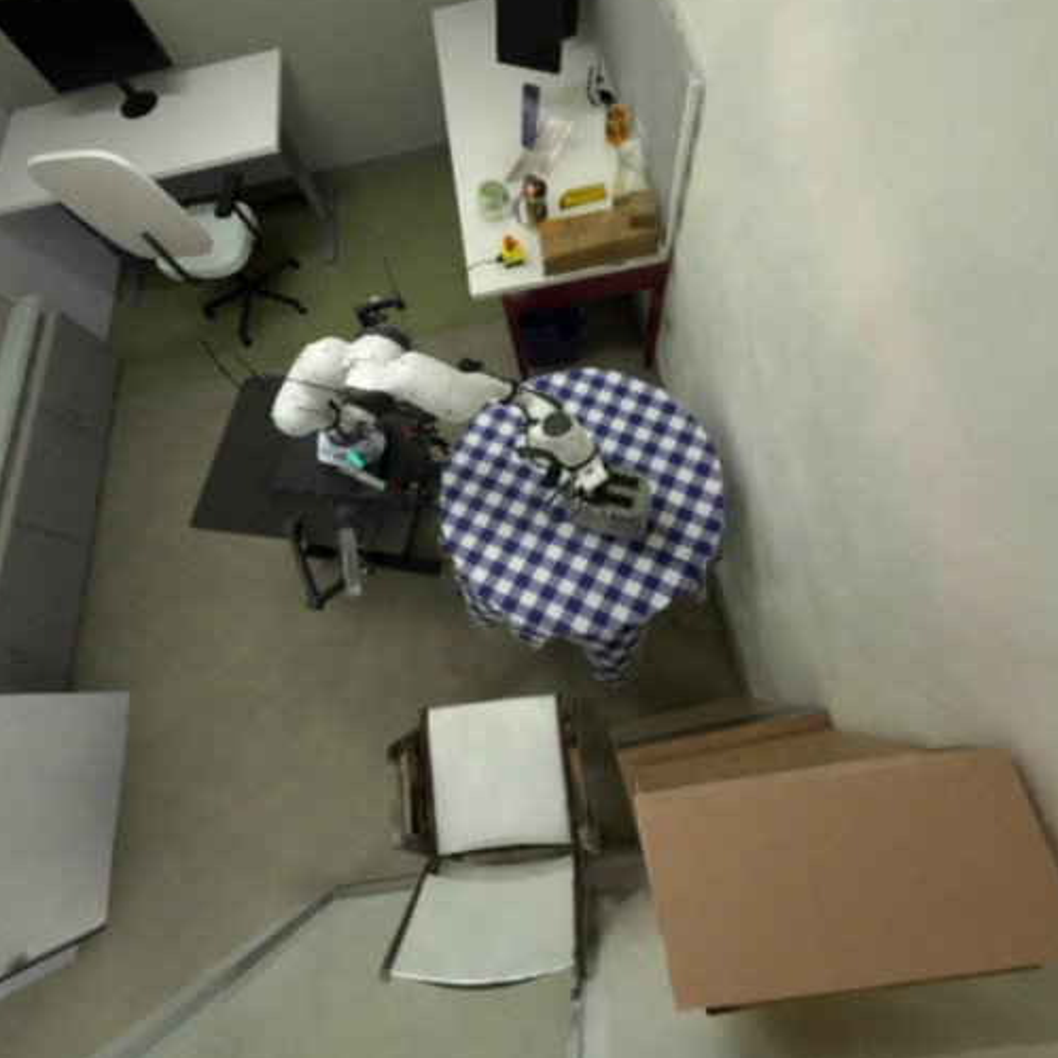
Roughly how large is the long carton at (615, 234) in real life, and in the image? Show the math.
Physical span ~ 43.5 cm
Opposite edges: (540, 249), (657, 226)
Span in pixels = sqrt((657 - 540)**2 + (249 - 226)**2) = 119 px
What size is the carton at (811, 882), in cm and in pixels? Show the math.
Physical span ~ 54.2 cm
Opposite edges: (655, 907), (1049, 846)
Span in pixels = sqrt((1049 - 655)**2 + (907 - 846)**2) = 399 px
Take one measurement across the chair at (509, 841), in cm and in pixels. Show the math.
Physical span ~ 56.7 cm
Opposite edges: (392, 838), (599, 844)
Span in pixels = sqrt((599 - 392)**2 + (844 - 838)**2) = 207 px
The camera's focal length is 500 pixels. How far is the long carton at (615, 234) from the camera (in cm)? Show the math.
Depth = focal length * physical span / span in pixels = 500 * 43.5 / 119 = 182.8 cm
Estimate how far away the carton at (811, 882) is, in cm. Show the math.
Depth = focal length * physical span / span in pixels = 500 * 54.2 / 399 = 67.9 cm
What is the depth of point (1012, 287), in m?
0.616
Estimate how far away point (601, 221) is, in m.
1.878
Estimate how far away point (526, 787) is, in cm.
152.8
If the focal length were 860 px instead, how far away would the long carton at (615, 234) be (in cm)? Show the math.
Depth = focal length * physical span / span in pixels = 860 * 43.5 / 119 = 314.4 cm
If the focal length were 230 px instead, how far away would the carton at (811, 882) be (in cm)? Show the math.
Depth = focal length * physical span / span in pixels = 230 * 54.2 / 399 = 31.2 cm
